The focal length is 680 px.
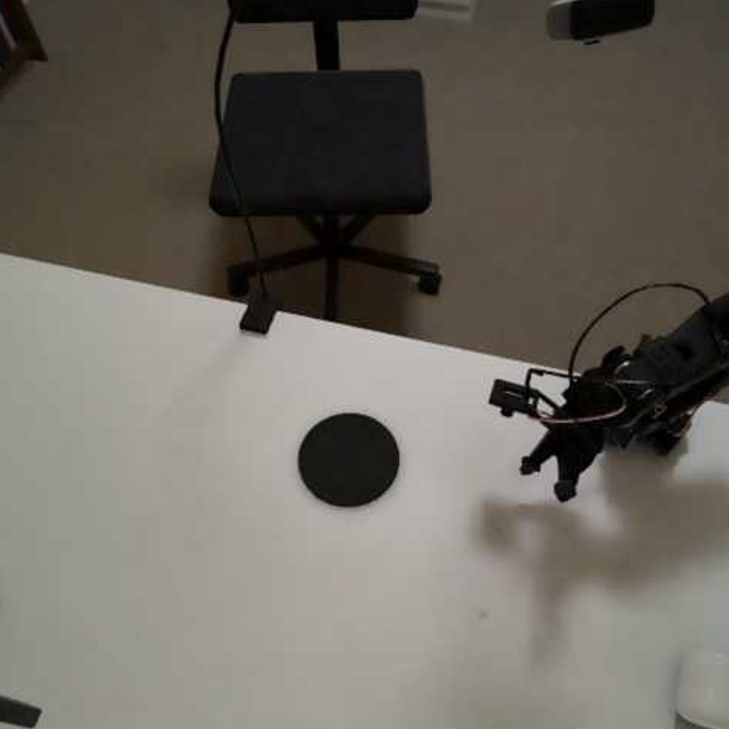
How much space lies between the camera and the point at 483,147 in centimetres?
221.4

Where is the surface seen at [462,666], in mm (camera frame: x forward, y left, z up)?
(682, -98, -304)

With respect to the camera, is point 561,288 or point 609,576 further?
point 561,288

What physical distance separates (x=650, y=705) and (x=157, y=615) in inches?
19.87

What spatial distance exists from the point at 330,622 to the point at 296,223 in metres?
1.52

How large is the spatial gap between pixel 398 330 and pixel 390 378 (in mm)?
961

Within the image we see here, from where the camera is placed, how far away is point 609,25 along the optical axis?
404 mm

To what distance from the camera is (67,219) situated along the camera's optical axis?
2.08 meters

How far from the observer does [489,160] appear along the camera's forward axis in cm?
218.1

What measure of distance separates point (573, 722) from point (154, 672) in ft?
1.37

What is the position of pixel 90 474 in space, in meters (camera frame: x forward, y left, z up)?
(0.806, 0.327, -0.131)

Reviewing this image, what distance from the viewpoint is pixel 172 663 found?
689 mm

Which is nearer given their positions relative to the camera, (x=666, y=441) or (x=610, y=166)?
(x=666, y=441)

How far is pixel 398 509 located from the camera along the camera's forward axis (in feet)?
2.54

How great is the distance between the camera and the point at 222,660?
0.69 metres

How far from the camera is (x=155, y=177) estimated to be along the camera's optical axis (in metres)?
2.17

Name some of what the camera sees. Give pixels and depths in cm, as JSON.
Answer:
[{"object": "white cup", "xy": [726, 678], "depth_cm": 61.5}]
